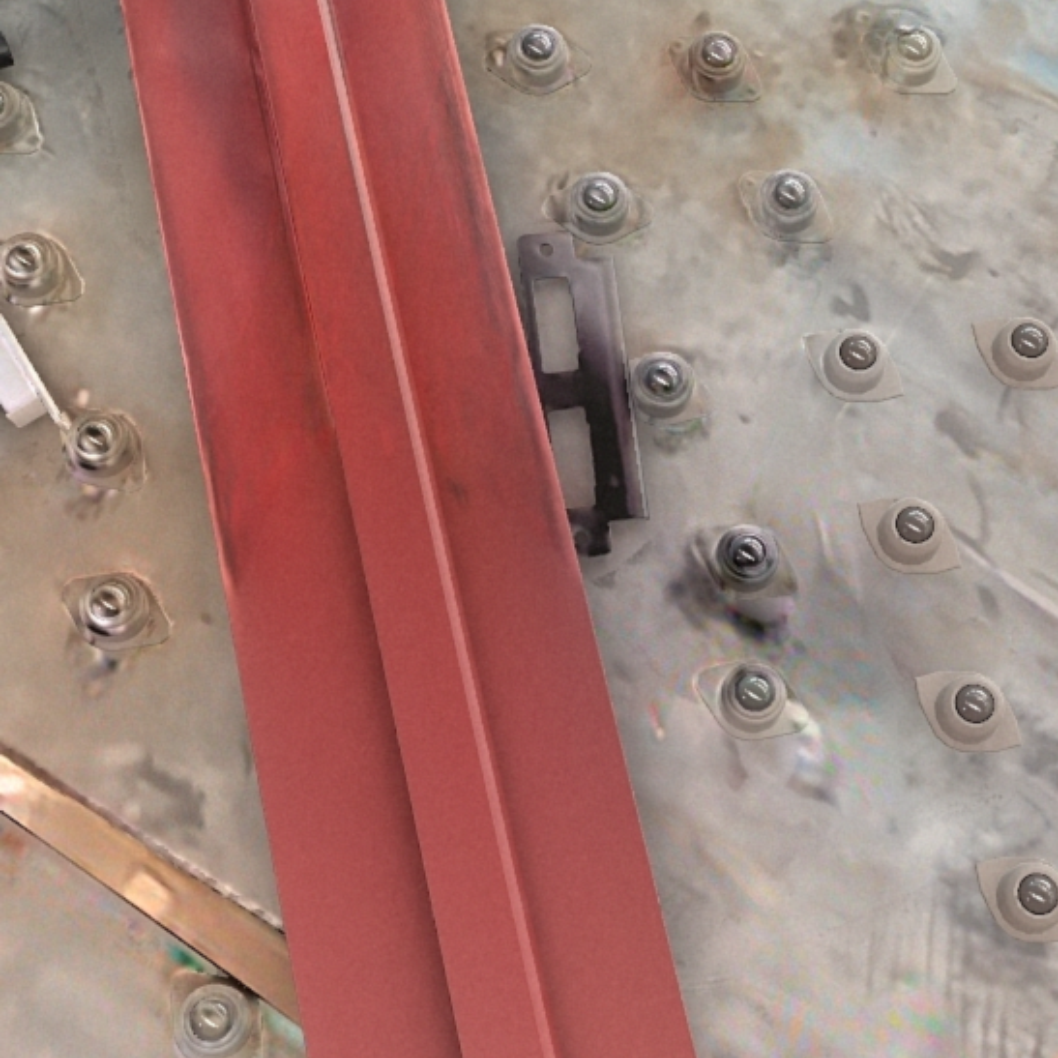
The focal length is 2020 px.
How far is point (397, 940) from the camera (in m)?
0.709
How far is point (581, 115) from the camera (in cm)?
86.9
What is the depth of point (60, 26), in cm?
87.3
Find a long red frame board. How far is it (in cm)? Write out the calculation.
Location: (275, 186)
Opposite edges: (209, 499), (548, 439)
Span in pixels = sqrt((548 - 209)^2 + (499 - 439)^2) = 344 px
Actual span: about 13.0 cm
Distance from the camera = focal length * actual span / span in pixels = 2020 * 13.0 / 344 = 76.3 cm
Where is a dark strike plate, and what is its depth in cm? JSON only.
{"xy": [606, 385], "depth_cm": 82.2}
